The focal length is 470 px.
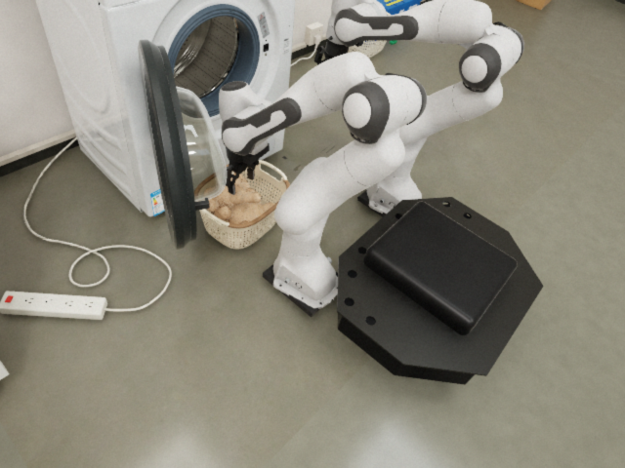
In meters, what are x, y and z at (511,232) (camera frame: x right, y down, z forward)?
(0.737, -0.005, 1.746)

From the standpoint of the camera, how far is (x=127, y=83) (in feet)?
3.79

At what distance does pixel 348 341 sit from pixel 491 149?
120.6 cm

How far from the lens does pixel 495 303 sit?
131.1 centimetres

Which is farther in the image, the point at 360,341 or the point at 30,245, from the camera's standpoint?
the point at 30,245

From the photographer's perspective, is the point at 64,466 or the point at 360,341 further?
the point at 360,341

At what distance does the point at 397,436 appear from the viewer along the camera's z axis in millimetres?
1199

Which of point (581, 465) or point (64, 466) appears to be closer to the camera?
point (64, 466)

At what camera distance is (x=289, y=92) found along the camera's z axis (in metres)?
1.06

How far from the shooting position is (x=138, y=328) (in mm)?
1289

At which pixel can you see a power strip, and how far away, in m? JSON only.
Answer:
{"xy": [25, 301], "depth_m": 1.256}

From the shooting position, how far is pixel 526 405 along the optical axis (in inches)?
51.41

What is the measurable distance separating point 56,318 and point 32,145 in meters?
0.68

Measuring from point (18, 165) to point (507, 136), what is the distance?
200.0 centimetres

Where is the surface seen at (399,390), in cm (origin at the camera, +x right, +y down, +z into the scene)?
(23.8, 42.9, 128.0)

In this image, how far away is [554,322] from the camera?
150.5 cm

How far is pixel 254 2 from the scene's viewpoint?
1324 millimetres

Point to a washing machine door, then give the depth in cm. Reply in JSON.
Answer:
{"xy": [201, 175], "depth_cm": 101.5}

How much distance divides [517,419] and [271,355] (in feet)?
2.25
